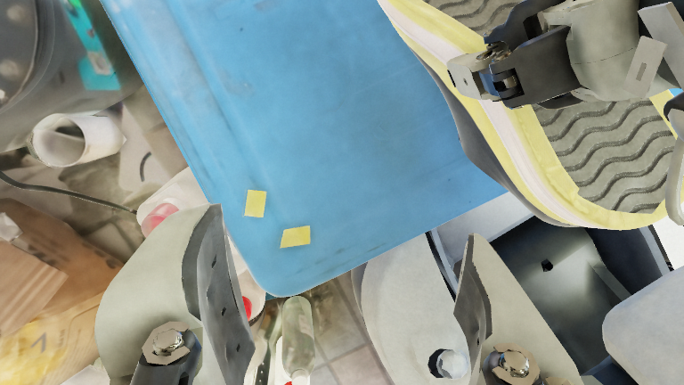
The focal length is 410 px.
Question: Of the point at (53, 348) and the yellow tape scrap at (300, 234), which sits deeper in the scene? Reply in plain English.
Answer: The point at (53, 348) is further away.

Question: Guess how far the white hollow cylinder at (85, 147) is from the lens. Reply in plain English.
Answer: Approximately 26.7 inches.

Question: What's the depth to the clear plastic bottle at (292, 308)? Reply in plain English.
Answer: It's 35.4 inches away.

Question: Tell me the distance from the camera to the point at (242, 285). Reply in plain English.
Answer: Maybe 27.9 inches.

